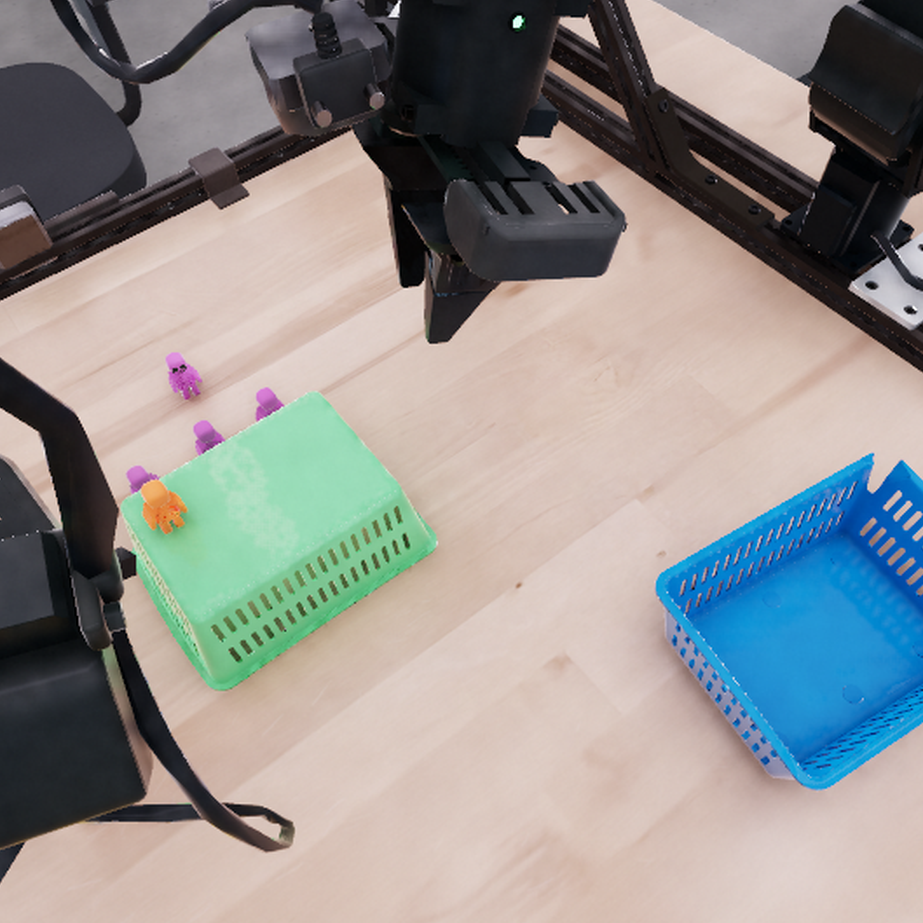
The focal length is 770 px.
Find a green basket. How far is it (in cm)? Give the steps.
Position in the image: (262, 491)
Endpoints: (157, 608), (376, 459)
Size in pixels = √((376 − 157)² + (608 − 459)²) = 265 px
Real size ≈ 15.6 cm
Depth = focal length × real size ÷ size in pixels = 770 × 15.6 ÷ 265 = 45.3 cm
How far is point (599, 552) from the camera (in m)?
0.451
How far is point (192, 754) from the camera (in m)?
0.404
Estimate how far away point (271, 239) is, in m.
0.599
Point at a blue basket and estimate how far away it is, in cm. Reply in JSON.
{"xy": [827, 695], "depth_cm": 40.0}
